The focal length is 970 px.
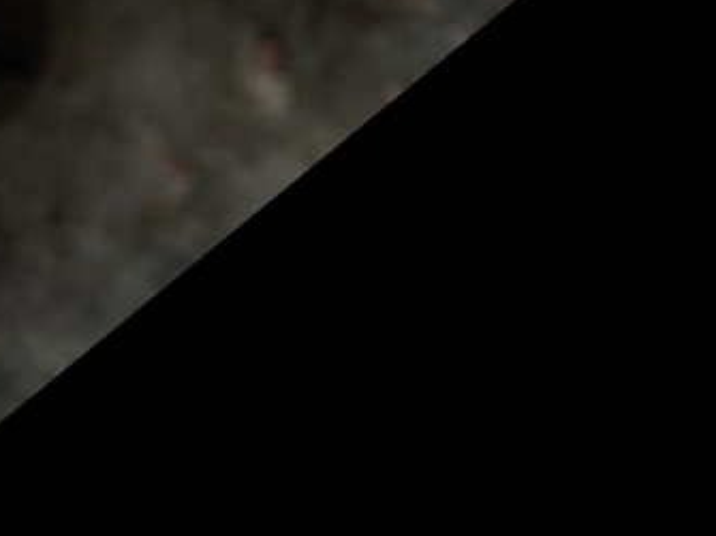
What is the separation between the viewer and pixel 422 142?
3.548 ft

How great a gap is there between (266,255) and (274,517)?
0.343 metres

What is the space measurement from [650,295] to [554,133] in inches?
8.72

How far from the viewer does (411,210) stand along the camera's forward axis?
3.402 feet

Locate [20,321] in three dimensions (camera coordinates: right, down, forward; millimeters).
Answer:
(-448, 70, 1253)

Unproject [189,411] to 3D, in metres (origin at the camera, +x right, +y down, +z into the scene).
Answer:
(-0.195, 0.166, 1.109)

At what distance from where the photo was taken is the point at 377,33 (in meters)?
1.085

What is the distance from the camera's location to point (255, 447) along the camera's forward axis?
1.007 meters

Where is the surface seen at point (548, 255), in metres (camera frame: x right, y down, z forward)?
(0.167, -0.011, 0.892)

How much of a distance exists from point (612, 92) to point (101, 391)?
2.370 feet

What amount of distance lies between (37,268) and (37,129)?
212 mm

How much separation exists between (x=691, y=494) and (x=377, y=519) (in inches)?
10.76

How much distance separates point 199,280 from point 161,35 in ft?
1.093

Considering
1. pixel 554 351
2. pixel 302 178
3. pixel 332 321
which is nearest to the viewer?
pixel 554 351

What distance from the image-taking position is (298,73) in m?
1.095

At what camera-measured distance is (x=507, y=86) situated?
1.038 m

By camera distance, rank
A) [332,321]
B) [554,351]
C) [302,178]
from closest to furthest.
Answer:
[554,351]
[332,321]
[302,178]

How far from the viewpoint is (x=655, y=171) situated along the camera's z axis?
2.838 ft

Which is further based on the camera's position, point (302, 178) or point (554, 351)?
point (302, 178)

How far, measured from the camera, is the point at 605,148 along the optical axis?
91.2 cm

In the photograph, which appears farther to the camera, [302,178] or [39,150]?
[302,178]

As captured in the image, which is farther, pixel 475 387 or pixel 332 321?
pixel 332 321

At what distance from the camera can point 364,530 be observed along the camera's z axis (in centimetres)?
86.4
